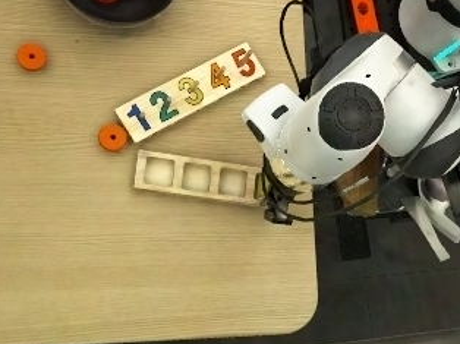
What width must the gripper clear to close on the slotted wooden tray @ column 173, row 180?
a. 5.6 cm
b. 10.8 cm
a. 5.6 cm
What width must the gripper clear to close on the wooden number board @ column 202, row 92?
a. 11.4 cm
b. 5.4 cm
b. 5.4 cm
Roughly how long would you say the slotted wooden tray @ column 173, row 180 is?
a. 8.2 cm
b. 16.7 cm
b. 16.7 cm
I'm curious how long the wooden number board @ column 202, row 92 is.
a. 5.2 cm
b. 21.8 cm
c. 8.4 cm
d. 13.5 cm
b. 21.8 cm
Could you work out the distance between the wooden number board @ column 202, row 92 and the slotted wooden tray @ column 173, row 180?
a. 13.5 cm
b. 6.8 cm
a. 13.5 cm
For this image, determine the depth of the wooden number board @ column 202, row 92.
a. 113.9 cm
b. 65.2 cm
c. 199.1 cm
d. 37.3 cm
a. 113.9 cm
